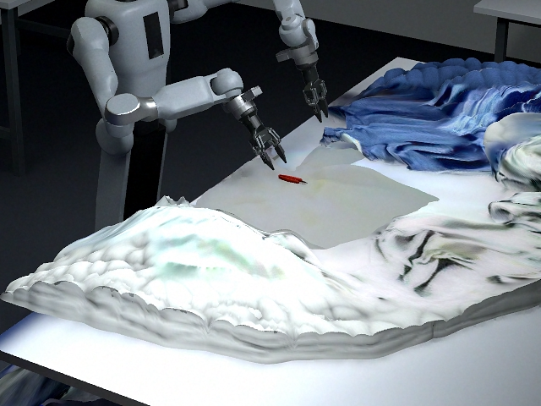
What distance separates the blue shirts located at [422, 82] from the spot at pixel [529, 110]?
Approx. 0.50 meters
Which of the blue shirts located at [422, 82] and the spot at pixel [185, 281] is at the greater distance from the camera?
The blue shirts located at [422, 82]
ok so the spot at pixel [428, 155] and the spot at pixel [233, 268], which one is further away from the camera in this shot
The spot at pixel [428, 155]
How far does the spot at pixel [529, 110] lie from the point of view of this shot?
Approx. 4.84 meters
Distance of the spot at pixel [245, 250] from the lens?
Approx. 4.00 meters
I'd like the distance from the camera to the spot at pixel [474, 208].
Approx. 4.44 meters
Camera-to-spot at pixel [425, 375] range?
Approx. 3.61 meters
